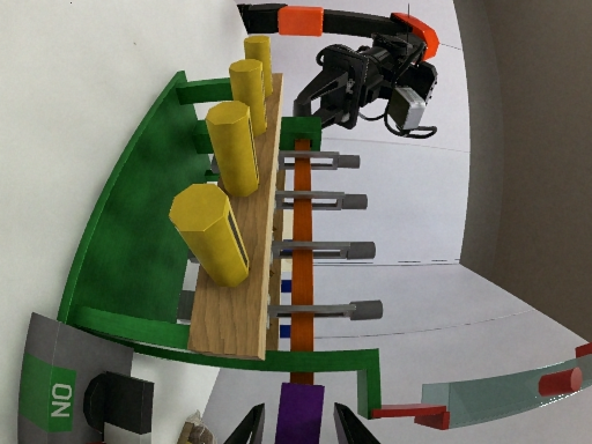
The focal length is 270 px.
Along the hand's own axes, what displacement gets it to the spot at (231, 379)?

96 mm to the left, then 93 mm down, then 219 mm forward

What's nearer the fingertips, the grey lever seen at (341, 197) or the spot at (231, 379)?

The grey lever seen at (341, 197)

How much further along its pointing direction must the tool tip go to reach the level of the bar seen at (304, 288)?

25 mm

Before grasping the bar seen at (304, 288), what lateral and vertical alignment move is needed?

4 mm to the right, then 74 mm up

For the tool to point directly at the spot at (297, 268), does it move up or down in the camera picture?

Up

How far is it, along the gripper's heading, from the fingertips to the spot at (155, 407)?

31 mm

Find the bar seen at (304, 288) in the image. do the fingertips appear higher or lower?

Lower

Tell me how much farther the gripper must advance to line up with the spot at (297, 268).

31 mm

